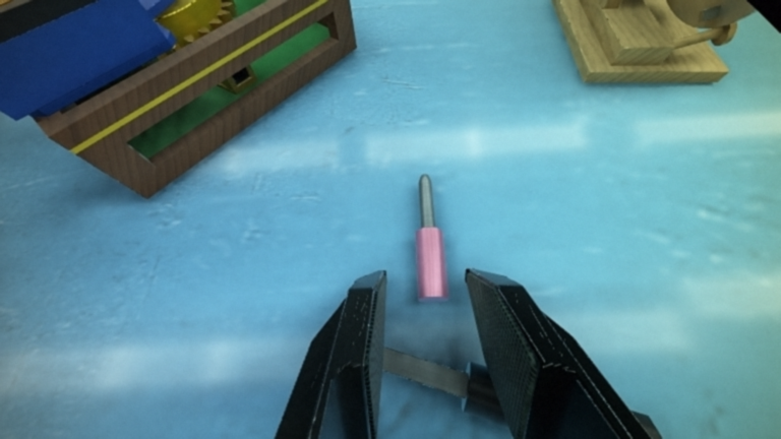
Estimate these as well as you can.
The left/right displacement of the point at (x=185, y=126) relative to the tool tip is 12.0 cm to the left.
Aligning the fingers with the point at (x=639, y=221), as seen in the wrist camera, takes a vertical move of 1.5 cm up.
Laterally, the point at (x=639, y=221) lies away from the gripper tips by 9.4 cm to the right.
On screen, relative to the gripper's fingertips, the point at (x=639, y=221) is higher.
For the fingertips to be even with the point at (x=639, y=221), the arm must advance 2.1 cm.
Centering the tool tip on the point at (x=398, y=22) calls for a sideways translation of 1.3 cm to the left.
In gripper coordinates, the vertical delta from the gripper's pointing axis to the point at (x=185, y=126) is 5.2 cm up.
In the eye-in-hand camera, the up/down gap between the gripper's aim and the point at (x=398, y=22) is 11.9 cm up.
